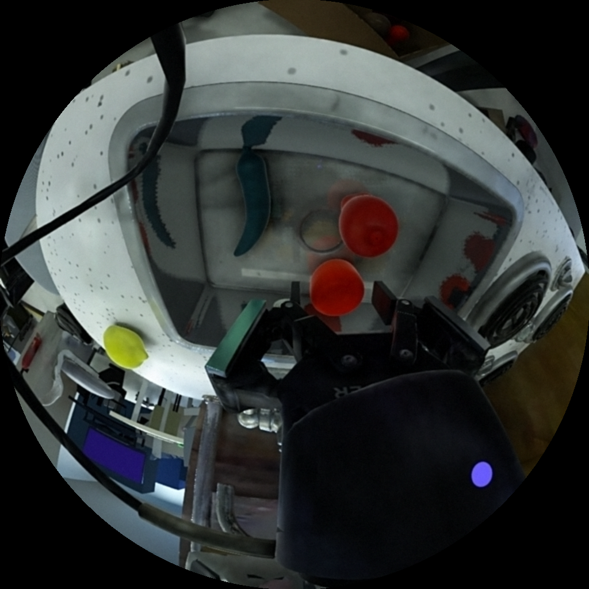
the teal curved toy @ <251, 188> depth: 5 inches.
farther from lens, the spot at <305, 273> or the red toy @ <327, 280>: The spot at <305, 273>.
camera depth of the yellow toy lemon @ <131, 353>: 5 inches.
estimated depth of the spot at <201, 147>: 4 inches.
